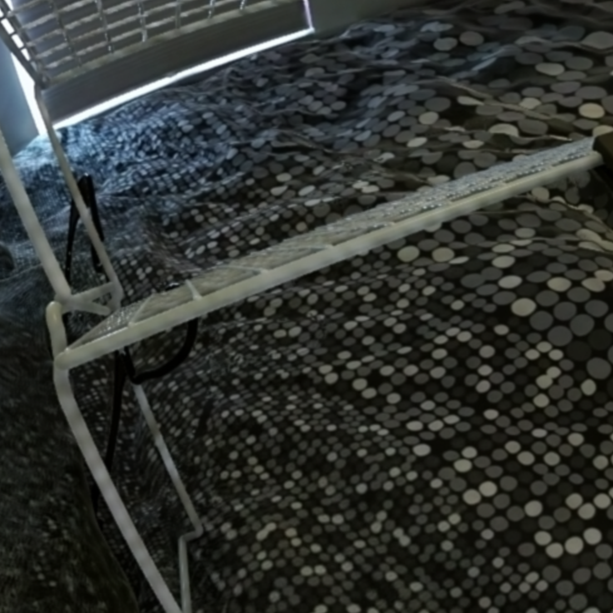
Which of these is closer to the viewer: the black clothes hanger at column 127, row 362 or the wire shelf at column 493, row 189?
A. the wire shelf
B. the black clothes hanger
A

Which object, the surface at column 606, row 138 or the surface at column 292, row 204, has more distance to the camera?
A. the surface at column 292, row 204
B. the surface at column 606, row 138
A

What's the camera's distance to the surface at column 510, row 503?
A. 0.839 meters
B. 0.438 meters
B

